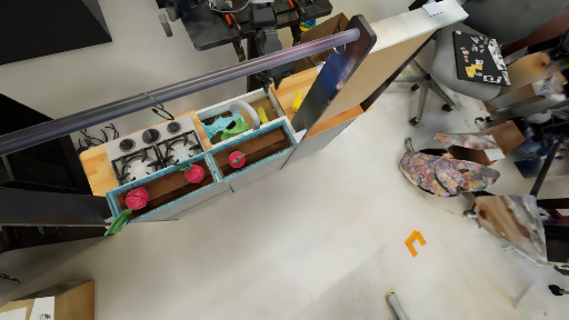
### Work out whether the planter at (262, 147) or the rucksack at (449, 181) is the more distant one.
The rucksack.

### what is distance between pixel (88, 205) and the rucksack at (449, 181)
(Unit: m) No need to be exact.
About 1.84 m.

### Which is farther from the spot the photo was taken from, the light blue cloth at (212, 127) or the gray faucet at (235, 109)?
The light blue cloth.

